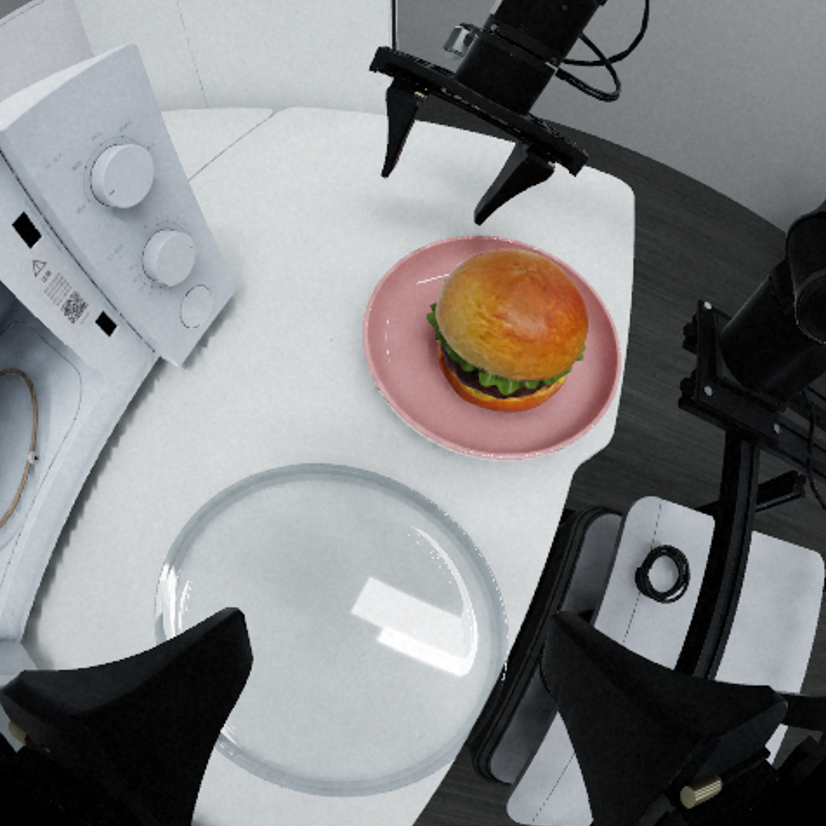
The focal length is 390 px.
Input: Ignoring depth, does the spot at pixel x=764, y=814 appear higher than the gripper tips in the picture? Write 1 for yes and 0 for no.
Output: 0.
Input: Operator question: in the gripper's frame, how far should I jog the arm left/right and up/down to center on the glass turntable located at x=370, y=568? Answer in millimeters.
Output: To center the glass turntable located at x=370, y=568 on the tool axis, the gripper moves 21 millimeters to the left and 54 millimeters down.
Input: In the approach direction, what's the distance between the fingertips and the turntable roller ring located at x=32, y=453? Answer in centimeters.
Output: It's 12.5 centimeters.
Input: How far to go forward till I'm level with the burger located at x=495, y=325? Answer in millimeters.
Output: 127 millimeters along the approach axis.
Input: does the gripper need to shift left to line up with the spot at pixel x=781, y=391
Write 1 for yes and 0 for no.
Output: 0
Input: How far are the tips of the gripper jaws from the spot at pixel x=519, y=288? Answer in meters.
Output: That's about 0.192 meters.
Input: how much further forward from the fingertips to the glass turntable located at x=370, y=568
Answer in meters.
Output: About 0.142 meters along the axis.
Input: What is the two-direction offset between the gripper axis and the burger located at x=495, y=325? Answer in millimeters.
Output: Aligning the claw with the burger located at x=495, y=325 in the gripper frame takes 53 millimeters to the right and 103 millimeters up.
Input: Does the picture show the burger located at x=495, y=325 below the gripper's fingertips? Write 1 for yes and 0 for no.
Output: 0.
